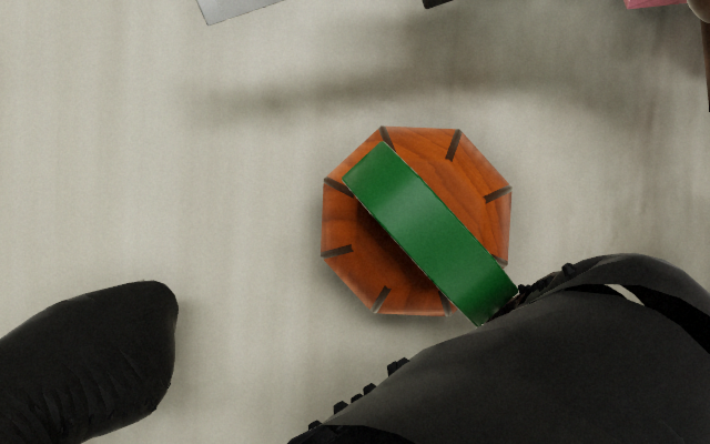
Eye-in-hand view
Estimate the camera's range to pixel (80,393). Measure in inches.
3.3 inches
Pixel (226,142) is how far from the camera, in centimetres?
12.5 centimetres
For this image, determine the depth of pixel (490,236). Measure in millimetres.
100 millimetres
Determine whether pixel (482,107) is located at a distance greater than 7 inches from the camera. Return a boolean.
False
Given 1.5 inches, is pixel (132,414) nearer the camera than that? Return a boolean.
False
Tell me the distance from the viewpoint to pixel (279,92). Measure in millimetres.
124 millimetres
